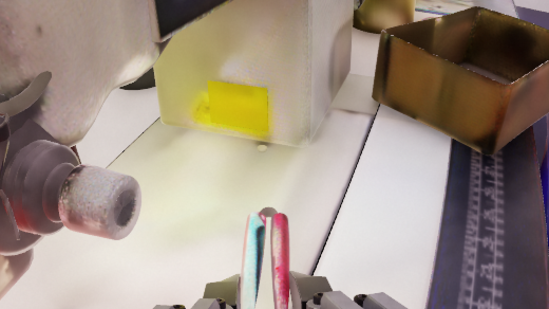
**Before approaching the brown box at <521, 61>, how far must I move horizontally and vertically to be lined up?
(1) 24.4 cm to the left and 13.0 cm down (2) 24.4 cm to the right and 13.0 cm down (3) 24.4 cm to the right and 13.0 cm up (4) 24.4 cm to the left and 13.0 cm up**
3

**how far forward must the claw go to be level with the brown box at <521, 61>
(1) 21.6 cm (2) 14.5 cm**
1

